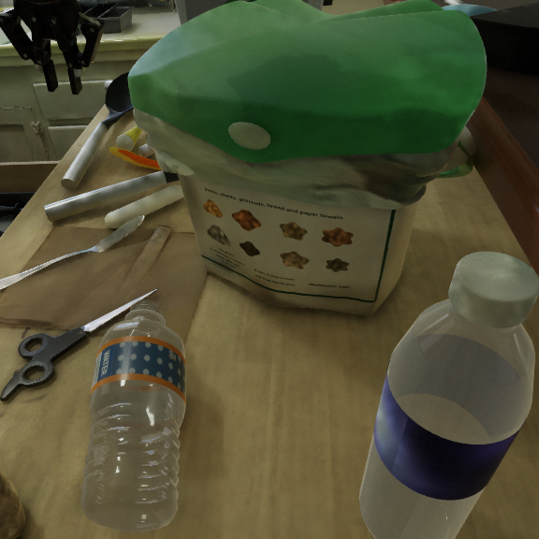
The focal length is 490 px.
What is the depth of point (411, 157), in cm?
31.8
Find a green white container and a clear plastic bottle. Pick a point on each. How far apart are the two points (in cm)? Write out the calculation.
Green white container: at (311, 154), depth ≈ 32.9 cm
Clear plastic bottle: at (128, 372), depth ≈ 34.5 cm
Gap across the image ≈ 19.6 cm
Depth gap = 34.5 - 32.9 = 1.6 cm
Straight-line distance = √(gap across the image² + depth gap²) = √(19.6² + 1.6²) = 19.7 cm
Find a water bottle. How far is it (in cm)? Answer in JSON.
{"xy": [450, 378], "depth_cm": 19.8}
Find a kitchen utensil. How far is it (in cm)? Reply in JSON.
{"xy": [118, 95], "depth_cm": 90.3}
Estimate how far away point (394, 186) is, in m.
0.34
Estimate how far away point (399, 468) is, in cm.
24.6
